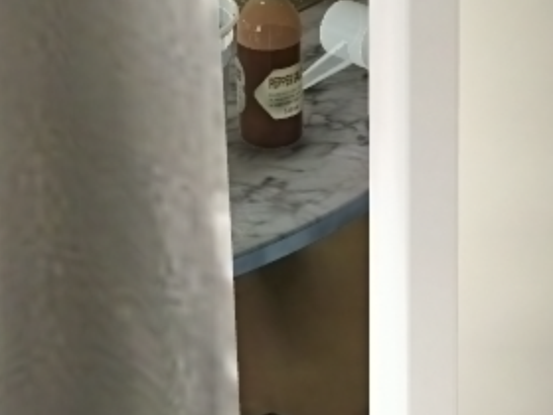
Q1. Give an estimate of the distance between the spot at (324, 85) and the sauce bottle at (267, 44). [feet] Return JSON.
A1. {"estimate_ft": 0.5}

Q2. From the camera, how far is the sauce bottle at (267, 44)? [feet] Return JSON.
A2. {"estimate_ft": 11.8}

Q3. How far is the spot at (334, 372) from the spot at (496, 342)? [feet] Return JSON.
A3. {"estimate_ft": 8.7}

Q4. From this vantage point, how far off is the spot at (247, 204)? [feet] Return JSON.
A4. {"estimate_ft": 11.7}

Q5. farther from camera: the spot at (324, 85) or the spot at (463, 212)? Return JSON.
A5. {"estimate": "spot at (324, 85)"}

